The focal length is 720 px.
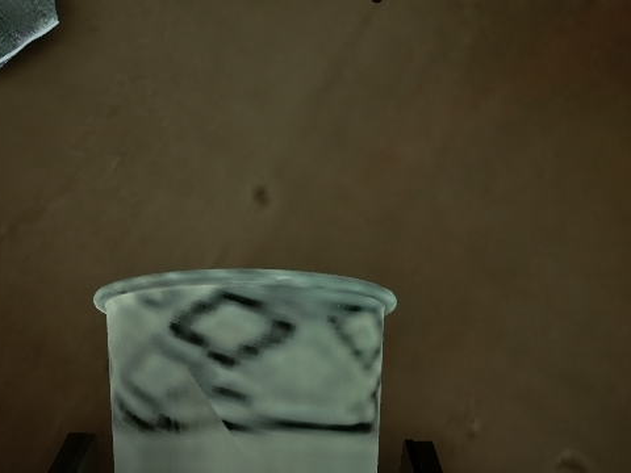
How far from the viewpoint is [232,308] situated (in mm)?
140

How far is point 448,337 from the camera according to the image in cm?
21.7

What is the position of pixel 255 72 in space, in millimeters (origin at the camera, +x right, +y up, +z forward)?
(-21, 56, 246)

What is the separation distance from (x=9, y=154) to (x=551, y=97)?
182 millimetres

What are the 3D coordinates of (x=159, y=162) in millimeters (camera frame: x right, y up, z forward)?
(-51, 24, 232)

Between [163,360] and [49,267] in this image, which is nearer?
[163,360]

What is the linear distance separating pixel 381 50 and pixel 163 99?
77 mm

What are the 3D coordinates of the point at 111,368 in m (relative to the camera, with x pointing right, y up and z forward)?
(-0.046, -0.030, 0.159)

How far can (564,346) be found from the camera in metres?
0.218

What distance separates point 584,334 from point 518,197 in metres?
0.047

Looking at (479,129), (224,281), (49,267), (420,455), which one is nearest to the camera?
(224,281)

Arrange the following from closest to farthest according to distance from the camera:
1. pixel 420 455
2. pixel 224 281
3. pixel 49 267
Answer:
1. pixel 224 281
2. pixel 420 455
3. pixel 49 267

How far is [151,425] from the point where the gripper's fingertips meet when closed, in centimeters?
5.5

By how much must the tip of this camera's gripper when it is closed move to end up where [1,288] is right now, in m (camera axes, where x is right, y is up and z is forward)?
(-0.078, 0.041, 0.023)

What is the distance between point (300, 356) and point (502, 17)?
170 mm

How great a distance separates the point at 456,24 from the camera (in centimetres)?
25.7

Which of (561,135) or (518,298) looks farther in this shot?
(561,135)

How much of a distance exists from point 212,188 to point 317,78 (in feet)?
0.177

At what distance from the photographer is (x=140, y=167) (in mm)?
231

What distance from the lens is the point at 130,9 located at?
0.253 metres

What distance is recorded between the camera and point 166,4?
254 millimetres

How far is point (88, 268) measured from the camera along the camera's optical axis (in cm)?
21.8

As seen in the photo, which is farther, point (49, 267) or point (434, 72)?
point (434, 72)

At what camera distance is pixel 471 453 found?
0.673 feet

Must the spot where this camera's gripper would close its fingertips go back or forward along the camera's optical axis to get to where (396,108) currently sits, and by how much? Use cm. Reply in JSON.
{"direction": "forward", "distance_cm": 5.1}

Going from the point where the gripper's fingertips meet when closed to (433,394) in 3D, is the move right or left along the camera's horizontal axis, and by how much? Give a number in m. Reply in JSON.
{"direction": "right", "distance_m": 0.052}
